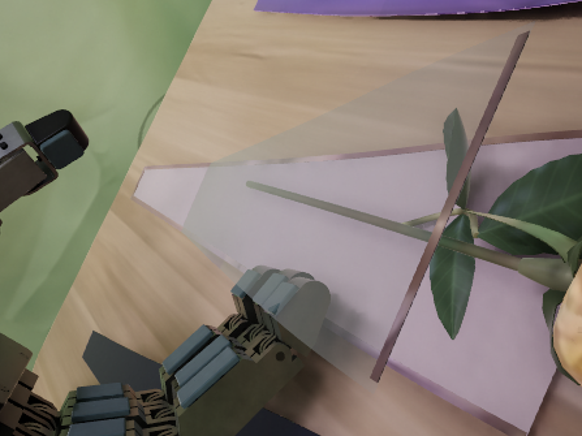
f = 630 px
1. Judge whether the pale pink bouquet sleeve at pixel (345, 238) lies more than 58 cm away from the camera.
no
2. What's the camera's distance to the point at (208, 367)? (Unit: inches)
Its depth is about 10.5 in.
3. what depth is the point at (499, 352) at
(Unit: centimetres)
Estimated at 23.4 cm.
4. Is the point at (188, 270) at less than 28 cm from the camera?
no
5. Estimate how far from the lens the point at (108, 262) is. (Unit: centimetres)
Looks like 55.8 cm.
